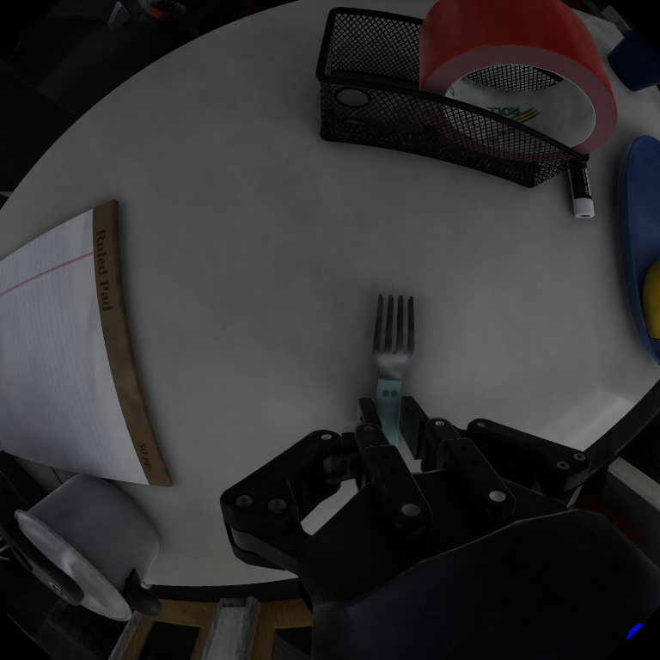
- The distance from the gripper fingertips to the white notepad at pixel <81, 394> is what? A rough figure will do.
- Approximately 0.23 m.
